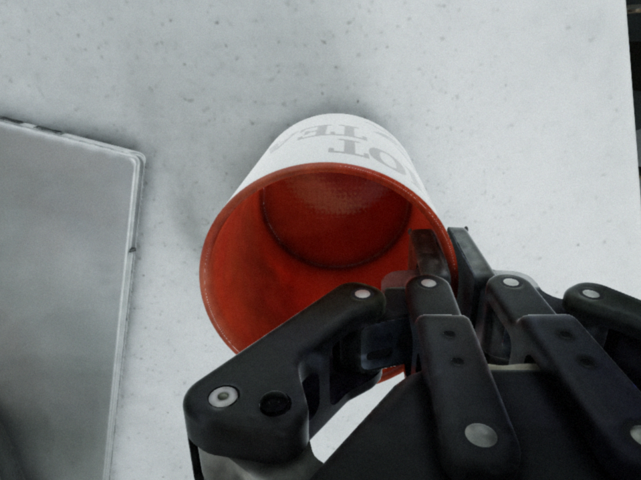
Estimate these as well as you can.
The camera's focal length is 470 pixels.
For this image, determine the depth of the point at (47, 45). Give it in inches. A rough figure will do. 9 inches
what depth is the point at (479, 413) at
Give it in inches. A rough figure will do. 3 inches
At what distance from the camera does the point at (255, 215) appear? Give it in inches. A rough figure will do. 9 inches
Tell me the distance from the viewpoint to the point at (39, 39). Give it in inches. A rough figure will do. 9 inches
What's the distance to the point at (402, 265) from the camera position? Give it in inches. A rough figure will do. 8 inches
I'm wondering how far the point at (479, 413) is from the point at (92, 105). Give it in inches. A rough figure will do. 9 inches
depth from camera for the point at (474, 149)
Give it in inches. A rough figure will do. 9 inches
